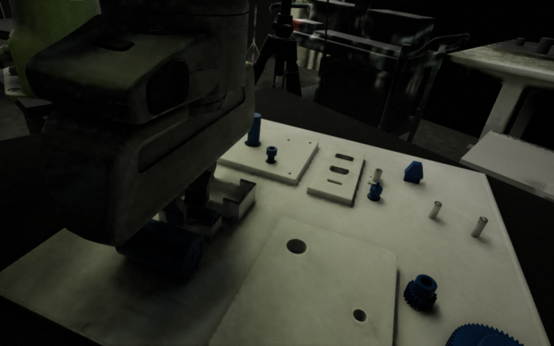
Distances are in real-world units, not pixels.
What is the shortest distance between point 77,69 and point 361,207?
0.928ft

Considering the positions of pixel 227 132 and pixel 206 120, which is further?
pixel 227 132

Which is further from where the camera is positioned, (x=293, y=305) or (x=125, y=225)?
(x=293, y=305)

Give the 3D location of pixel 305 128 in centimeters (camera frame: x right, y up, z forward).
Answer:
(4.6, 7.1, 52.5)

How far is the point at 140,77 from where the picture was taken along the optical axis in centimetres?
14.6

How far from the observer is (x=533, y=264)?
12.27 inches

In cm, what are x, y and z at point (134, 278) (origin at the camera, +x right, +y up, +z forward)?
(-10.6, -7.9, 24.2)

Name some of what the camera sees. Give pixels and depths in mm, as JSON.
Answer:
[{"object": "large blue cylinder", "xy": [156, 239], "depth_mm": 236}, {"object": "light stand", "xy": [281, 50], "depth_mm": 683}, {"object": "table", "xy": [529, 58], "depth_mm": 1427}, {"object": "small blue gear", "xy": [426, 285], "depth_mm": 249}]

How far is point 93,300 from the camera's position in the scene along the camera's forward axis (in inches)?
8.80

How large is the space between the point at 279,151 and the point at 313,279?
0.682 ft

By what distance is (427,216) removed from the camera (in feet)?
1.139

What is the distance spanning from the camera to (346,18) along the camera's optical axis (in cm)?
142.5

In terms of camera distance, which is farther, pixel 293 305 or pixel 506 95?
pixel 506 95

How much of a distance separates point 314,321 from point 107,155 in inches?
6.30

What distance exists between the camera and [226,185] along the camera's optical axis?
339 millimetres

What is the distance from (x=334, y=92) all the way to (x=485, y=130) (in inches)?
26.12

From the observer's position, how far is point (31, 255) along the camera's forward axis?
0.819ft

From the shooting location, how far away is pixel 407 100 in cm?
144.3
